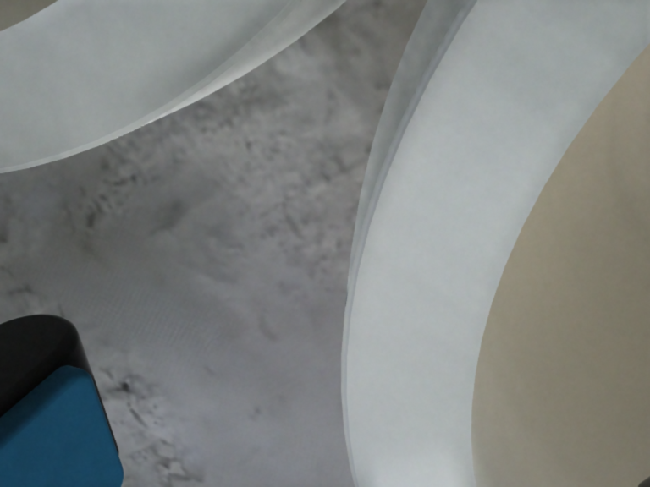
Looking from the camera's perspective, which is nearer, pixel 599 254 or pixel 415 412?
pixel 415 412

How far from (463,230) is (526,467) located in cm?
9.9

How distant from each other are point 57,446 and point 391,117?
6.1 centimetres

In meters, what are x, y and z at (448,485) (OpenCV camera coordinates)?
(0.020, 0.039, 0.117)

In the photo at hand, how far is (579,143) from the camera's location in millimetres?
224

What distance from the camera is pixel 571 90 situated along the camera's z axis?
8.7 centimetres

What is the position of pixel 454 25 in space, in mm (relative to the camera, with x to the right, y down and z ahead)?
(15, -26, 86)

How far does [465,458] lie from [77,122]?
7.8 cm

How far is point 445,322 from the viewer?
0.340 ft

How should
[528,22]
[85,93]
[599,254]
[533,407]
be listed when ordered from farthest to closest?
[599,254] → [533,407] → [85,93] → [528,22]

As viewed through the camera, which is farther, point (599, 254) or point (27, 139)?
point (599, 254)

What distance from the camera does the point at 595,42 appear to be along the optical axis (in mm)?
84

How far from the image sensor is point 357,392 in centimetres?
11.2

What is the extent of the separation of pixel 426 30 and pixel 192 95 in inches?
1.35

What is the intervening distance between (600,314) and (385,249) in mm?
150

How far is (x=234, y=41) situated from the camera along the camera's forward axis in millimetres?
98

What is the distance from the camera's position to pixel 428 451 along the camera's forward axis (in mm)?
114

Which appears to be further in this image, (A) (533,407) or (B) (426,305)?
(A) (533,407)

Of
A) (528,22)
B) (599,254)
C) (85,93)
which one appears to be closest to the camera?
(528,22)

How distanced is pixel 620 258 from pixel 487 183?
0.526 ft

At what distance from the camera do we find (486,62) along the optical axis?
0.087m

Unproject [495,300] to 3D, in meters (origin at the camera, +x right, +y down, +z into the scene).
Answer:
(0.045, 0.015, 0.192)

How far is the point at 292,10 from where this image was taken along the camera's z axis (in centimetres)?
9.5
